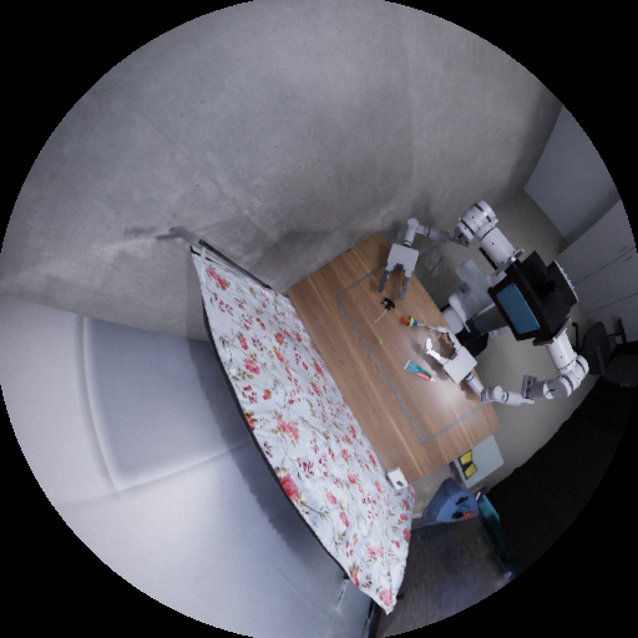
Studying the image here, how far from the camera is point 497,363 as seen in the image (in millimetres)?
1675

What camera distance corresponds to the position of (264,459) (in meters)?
0.51

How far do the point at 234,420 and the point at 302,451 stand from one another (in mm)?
920

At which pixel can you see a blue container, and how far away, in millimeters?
(442,512), 1156 millimeters

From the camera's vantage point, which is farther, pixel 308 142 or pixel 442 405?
pixel 442 405

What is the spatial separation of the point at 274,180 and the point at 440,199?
129.0 cm

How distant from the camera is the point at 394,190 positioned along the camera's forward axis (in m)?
1.07

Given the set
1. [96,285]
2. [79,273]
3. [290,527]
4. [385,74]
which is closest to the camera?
[385,74]

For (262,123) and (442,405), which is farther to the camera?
(442,405)

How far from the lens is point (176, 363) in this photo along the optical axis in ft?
3.75

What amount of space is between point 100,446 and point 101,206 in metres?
0.86

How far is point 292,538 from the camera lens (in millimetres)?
916

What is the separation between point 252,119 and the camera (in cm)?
46.7

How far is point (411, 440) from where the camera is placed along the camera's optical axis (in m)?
1.08

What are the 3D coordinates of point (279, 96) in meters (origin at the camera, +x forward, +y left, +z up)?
(0.429, 0.118, 0.669)

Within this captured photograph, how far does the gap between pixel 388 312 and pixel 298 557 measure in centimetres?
166.5

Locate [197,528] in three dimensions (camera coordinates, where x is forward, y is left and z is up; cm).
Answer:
(56.7, 53.4, -92.3)

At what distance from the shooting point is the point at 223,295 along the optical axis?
29.61 inches
